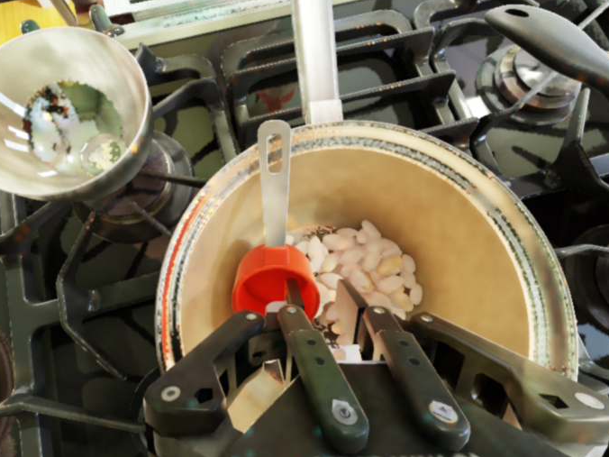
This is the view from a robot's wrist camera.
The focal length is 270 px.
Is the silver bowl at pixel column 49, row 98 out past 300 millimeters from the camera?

nope

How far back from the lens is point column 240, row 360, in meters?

It's about 0.112 meters away.

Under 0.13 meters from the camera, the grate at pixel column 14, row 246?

nope

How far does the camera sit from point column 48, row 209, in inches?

It's about 7.5 inches away.

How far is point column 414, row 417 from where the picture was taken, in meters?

Estimated at 0.073 meters.

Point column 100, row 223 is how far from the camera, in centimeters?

Close to 24.0 centimeters.

